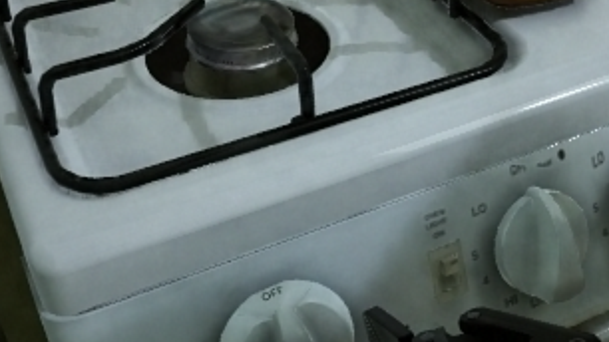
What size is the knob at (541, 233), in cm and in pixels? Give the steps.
Physical span ≈ 5.1 cm
Edge pixels: (537, 295), (545, 188)
Span in the image = sqrt((545 - 537)^2 + (295 - 188)^2) = 107 px
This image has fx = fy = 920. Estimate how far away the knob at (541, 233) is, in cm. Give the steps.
Distance from the camera = focal length * physical span / span in the image = 920 * 5.1 / 107 = 43.9 cm
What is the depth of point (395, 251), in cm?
42.0
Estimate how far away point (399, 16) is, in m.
0.54
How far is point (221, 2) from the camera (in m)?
0.52
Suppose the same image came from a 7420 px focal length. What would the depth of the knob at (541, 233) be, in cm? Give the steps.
Distance from the camera = focal length * physical span / span in the image = 7420 * 5.1 / 107 = 353.7 cm
